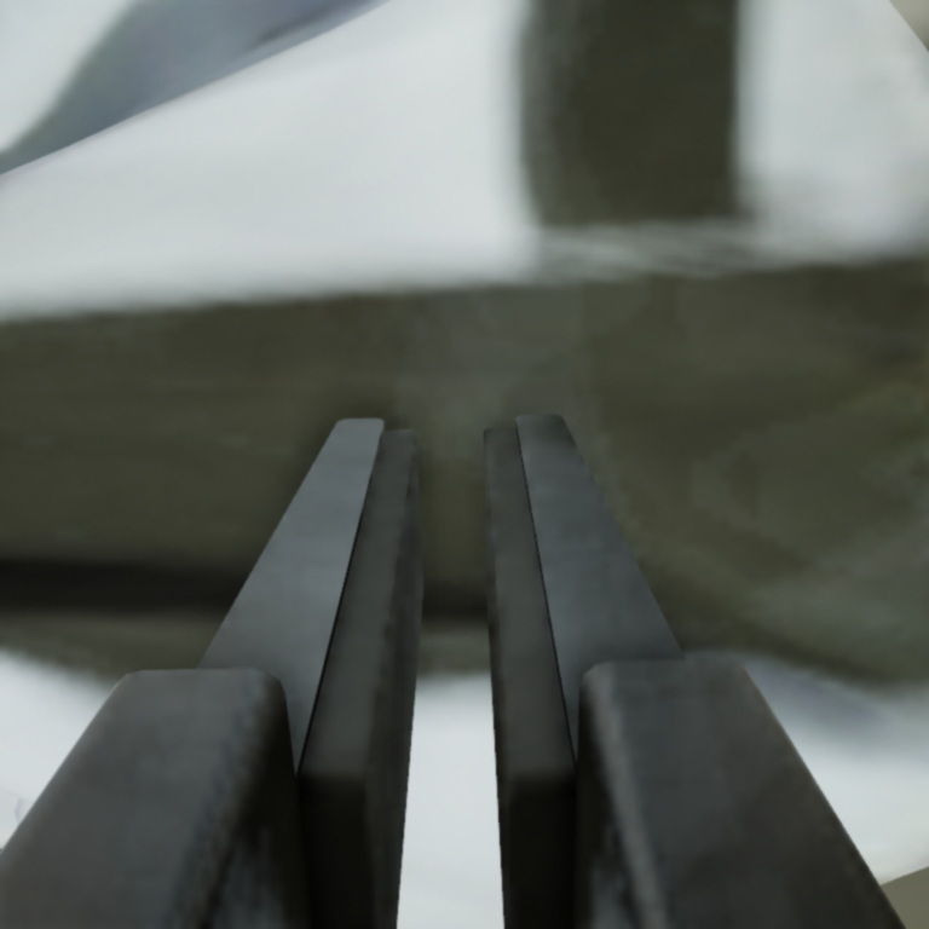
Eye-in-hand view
how much further forward from fingertips to the surface at column 443, row 534
(in centimeters) Answer in JSON. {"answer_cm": 2.3}
The surface at column 471, row 842 — how far ahead of the fingertips along the approach axis, in centimeters? Answer in JSON. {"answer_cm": 1.8}
Please report the distance between the fingertips and the surface at column 243, row 22. (in centimeters) Answer in JSON. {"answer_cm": 8.9}
How far above or below the gripper's pointing line is the surface at column 443, row 534 in the wrist camera image, in centimeters? Answer in JSON. Count up as positive. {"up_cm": -1.4}
The surface at column 471, row 842, left or right of the fingertips, and how much, in centimeters? Answer in JSON. Positive means right. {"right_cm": 0.2}
